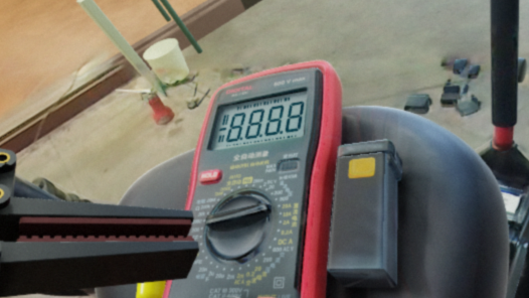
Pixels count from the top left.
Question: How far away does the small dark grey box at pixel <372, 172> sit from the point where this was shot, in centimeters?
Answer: Its depth is about 23.4 centimeters.

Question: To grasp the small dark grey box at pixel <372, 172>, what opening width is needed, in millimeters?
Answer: 33 millimeters, roughly.

